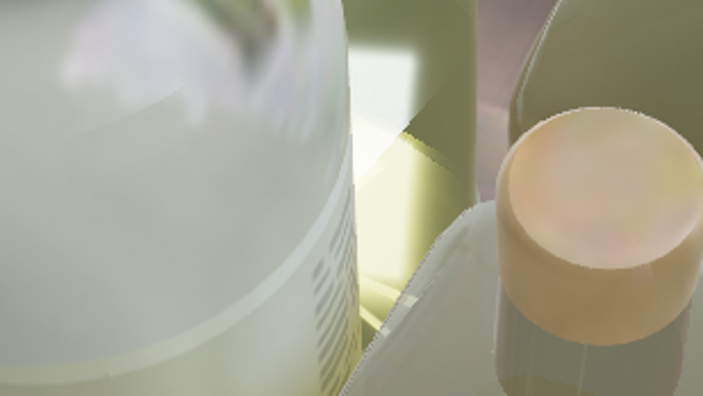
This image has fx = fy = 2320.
1. Give an estimate of the distance between the spot at column 117, row 262 and the spot at column 180, row 60. Measure in cm. Just the number.
2.8
2. In this picture, how far from the camera is the spot at column 255, row 51 in cm? Just the number.
30.2
3. How far does the spot at column 638, row 203 sit from the spot at column 576, row 208 in cm? Just the number.
0.8
4. Q: distance between the spot at column 551, row 290 and the spot at column 137, row 358 in cm? Just the number.
5.9
